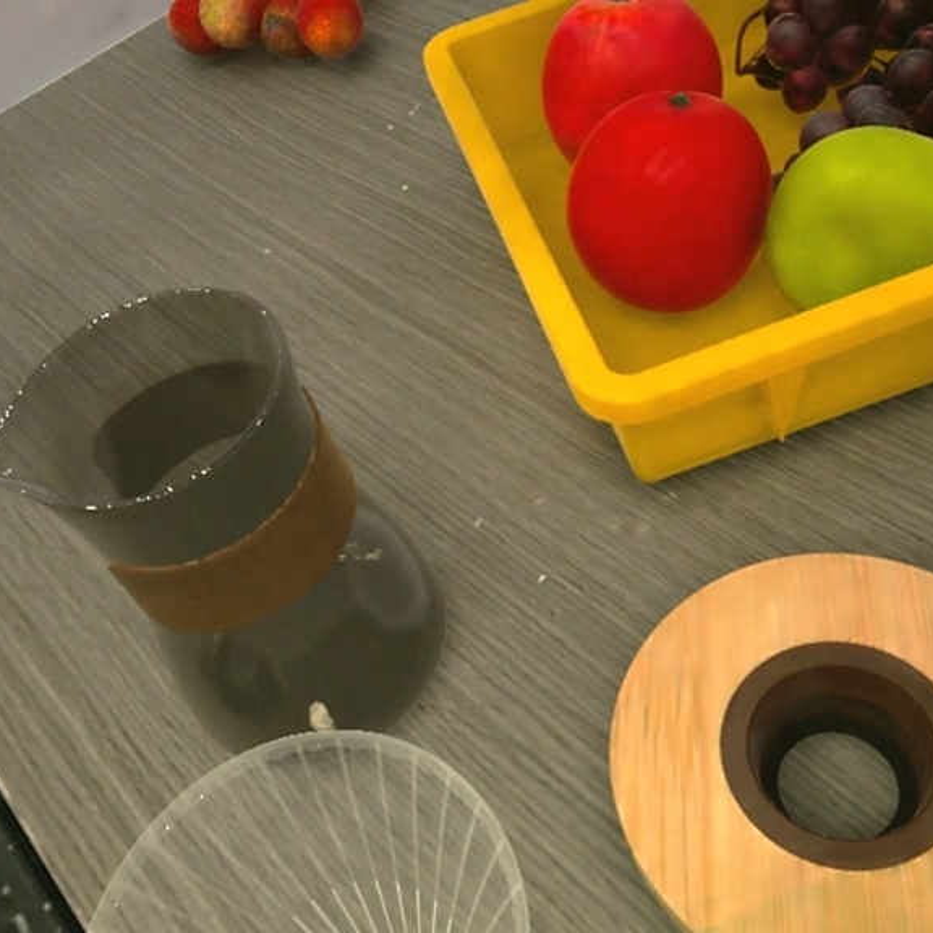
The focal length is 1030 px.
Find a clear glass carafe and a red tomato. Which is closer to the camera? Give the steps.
Clear glass carafe: pixel (143, 396), depth ≈ 28.6 cm
Red tomato: pixel (703, 214), depth ≈ 36.4 cm
Compare the depths: 28.6 < 36.4
Closer to the camera: clear glass carafe
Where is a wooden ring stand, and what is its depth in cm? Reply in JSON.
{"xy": [914, 634], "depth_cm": 28.1}
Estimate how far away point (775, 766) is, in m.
0.292
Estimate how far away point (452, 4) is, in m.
0.611
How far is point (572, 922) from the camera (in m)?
0.279
